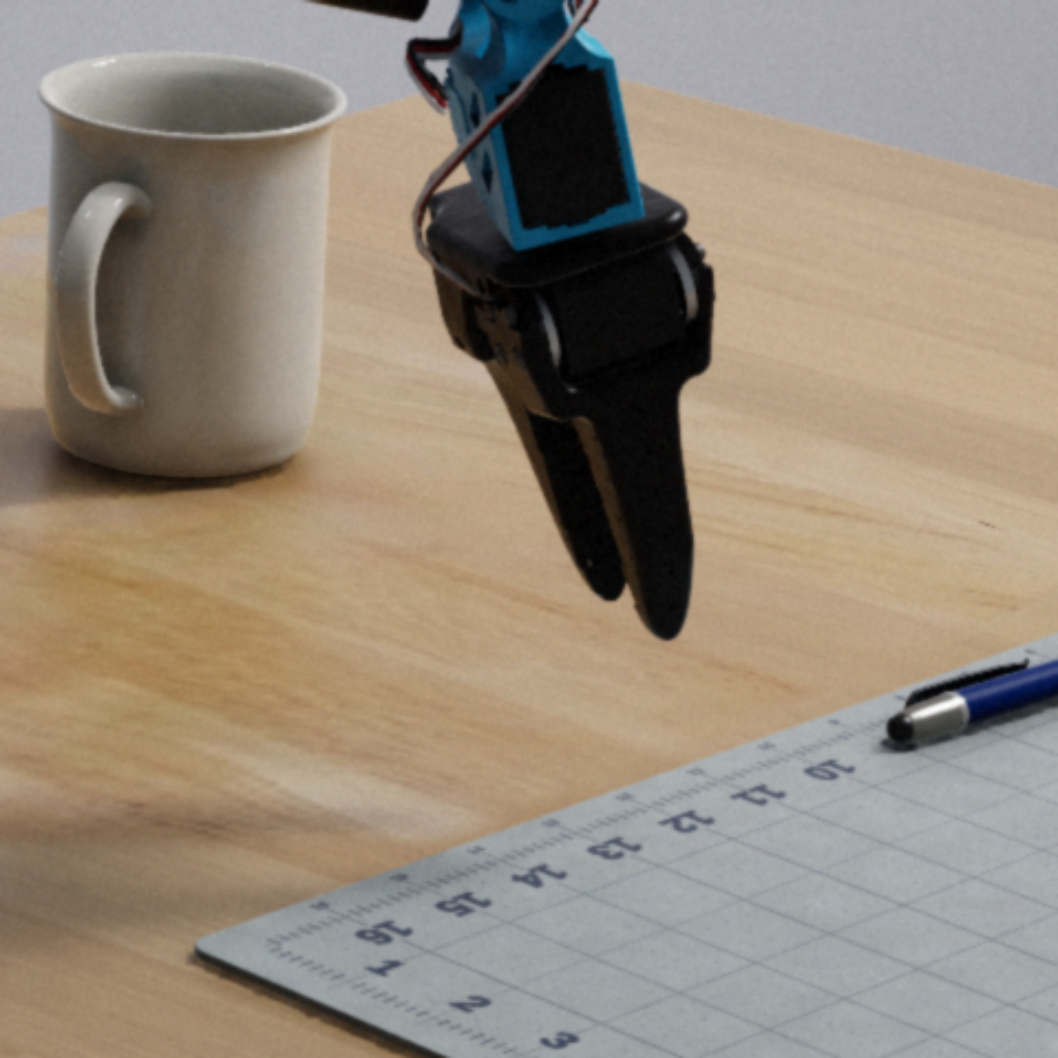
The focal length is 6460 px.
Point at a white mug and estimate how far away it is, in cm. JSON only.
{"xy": [228, 365], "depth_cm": 168.9}
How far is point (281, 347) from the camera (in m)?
1.697
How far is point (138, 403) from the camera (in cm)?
169.1
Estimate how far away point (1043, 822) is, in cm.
150.2
